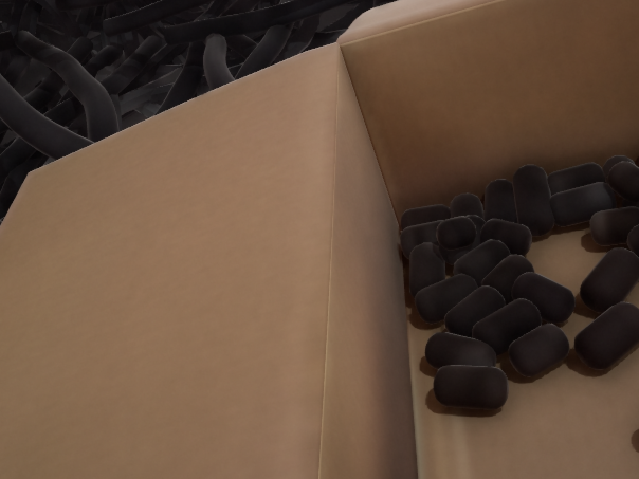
point (143, 297) camera depth: 29.2cm.
point (252, 260) distance to camera: 28.1cm.
point (617, 423) depth from viewpoint: 31.1cm.
point (254, 144) distance from lens: 33.9cm.
